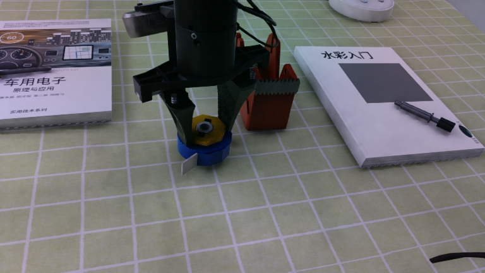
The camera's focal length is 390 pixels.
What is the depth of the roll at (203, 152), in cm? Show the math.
Actual span ≈ 5.6 cm
Endpoints: (180, 153), (229, 151)
Span in the image = √((229 − 180)² + (153 − 151)²) = 49 px
Depth = focal length × actual span ÷ span in the image = 390 × 5.6 ÷ 49 = 44.6 cm
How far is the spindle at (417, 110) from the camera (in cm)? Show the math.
Actual span ≈ 8.4 cm
Endpoints: (395, 100), (453, 128)
Span in the image = √((453 − 395)² + (128 − 100)²) = 64 px
Depth = focal length × actual span ÷ span in the image = 390 × 8.4 ÷ 64 = 51.2 cm
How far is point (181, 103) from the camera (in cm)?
38.0
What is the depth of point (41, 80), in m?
0.509
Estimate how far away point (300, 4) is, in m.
0.835
